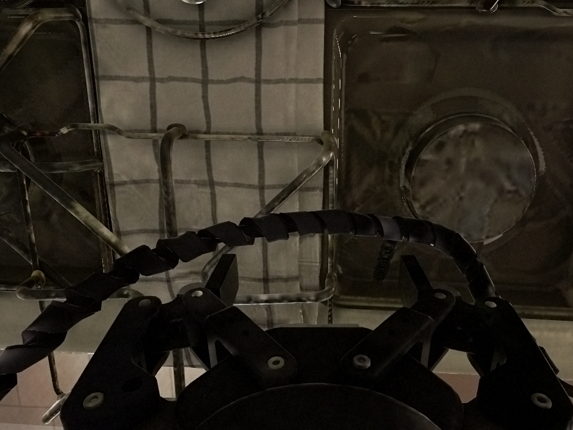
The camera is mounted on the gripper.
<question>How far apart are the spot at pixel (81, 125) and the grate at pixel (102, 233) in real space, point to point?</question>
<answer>I get 76 mm.</answer>
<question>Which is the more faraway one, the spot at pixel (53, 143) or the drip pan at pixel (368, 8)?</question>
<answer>The spot at pixel (53, 143) is the more distant one.</answer>
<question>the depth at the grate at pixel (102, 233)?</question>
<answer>Maybe 250 mm.</answer>
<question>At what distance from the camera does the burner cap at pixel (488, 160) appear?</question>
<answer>Depth: 254 mm.</answer>
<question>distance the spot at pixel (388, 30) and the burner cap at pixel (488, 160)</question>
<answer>About 118 mm apart.</answer>
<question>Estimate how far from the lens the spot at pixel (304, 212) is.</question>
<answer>The camera is 163 mm from the spot at pixel (304, 212).</answer>
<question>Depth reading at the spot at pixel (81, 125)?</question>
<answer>It's roughly 266 mm from the lens.</answer>
